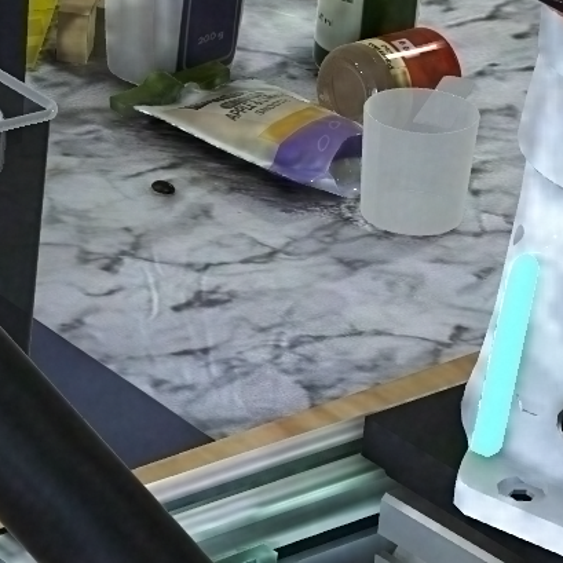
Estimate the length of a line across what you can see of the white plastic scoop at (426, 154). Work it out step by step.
Real size ≈ 4.8 cm
Edge pixels: (362, 152), (473, 157)
Size in the image = √((473 - 362)² + (157 - 152)²) = 111 px
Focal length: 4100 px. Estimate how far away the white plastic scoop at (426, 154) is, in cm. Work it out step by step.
Depth = focal length × real size / size in the image = 4100 × 4.8 / 111 = 177.3 cm
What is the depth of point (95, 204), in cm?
178.4
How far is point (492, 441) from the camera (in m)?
1.356
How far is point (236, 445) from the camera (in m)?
1.476
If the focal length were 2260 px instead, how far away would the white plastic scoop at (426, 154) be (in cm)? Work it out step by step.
Depth = focal length × real size / size in the image = 2260 × 4.8 / 111 = 97.7 cm
